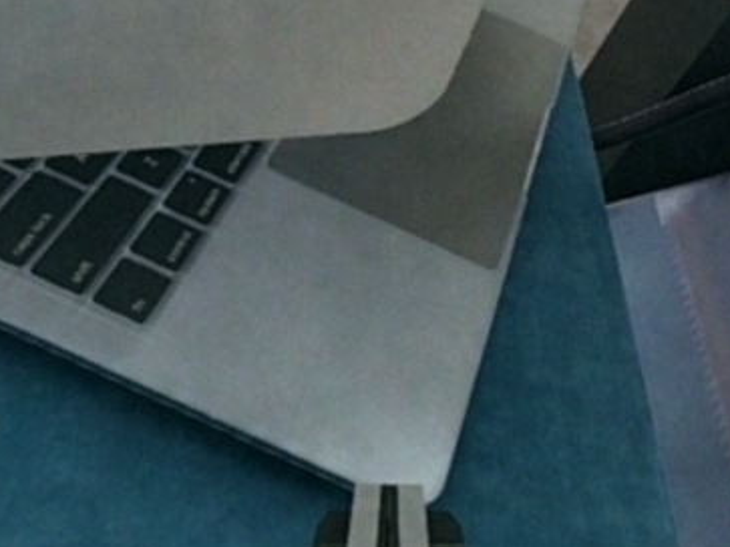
From the viewpoint of this photo, the spot at <336, 449> is 9in away.
Relative to the camera, the spot at <403, 228> sits at a depth of 11in.
The spot at <173, 312> sits 9in from the camera.
As the crow flies, the spot at <336, 449> to the silver laptop near <306, 272> is 2in.
Depth-wise, of the spot at <644, 69> and the silver laptop near <306, 272>, the nearer is the silver laptop near <306, 272>.
